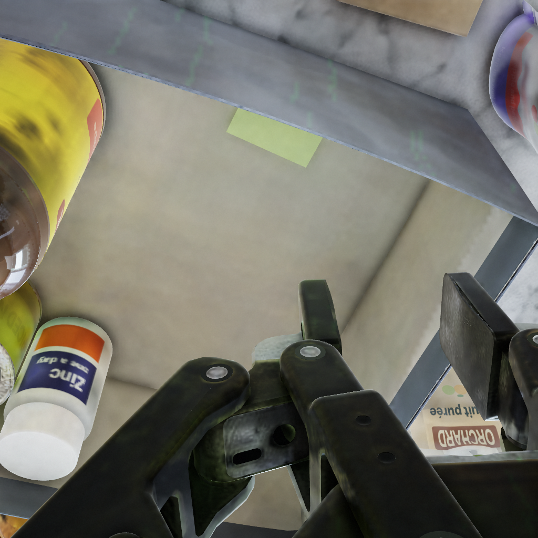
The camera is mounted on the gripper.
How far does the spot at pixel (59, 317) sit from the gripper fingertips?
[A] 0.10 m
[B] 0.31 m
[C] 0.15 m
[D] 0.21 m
[B] 0.31 m
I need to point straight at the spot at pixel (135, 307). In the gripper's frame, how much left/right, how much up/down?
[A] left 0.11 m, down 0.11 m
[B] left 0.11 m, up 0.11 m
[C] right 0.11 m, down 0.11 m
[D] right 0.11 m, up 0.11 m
[A] left 0.11 m, down 0.11 m
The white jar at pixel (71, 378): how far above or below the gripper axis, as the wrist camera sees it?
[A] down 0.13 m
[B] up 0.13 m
[A] down 0.13 m
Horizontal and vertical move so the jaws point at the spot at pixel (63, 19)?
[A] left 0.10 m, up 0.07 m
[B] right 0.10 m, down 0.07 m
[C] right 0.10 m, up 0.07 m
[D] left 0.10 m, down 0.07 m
[A] left 0.10 m, up 0.07 m
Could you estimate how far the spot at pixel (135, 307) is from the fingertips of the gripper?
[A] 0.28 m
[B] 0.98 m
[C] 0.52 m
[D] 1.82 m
[A] 0.28 m
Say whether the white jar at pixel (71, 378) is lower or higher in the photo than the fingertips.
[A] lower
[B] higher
[A] lower
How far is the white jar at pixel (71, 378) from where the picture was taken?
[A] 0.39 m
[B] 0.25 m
[A] 0.39 m
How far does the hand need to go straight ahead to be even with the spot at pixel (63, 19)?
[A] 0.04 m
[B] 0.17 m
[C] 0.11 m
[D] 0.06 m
[C] 0.11 m
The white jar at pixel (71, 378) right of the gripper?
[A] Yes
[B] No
[B] No
